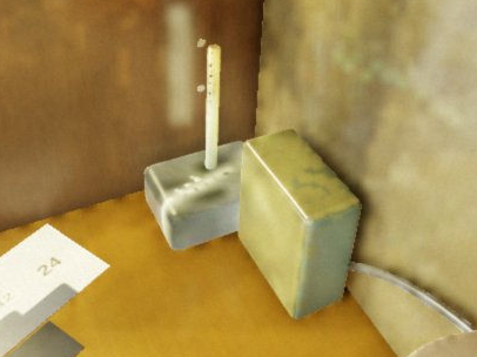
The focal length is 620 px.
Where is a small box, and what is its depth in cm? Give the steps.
Pixel: (314, 256)
Edges: (247, 141), (344, 287)
Span in pixels = √((344 - 247)² + (287 - 141)²) = 175 px
Real span ≈ 9.4 cm
Distance = focal length × real span / span in pixels = 620 × 9.4 / 175 = 33.3 cm
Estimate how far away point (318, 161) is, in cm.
32.5
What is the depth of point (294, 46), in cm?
34.4
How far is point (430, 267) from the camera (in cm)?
27.7
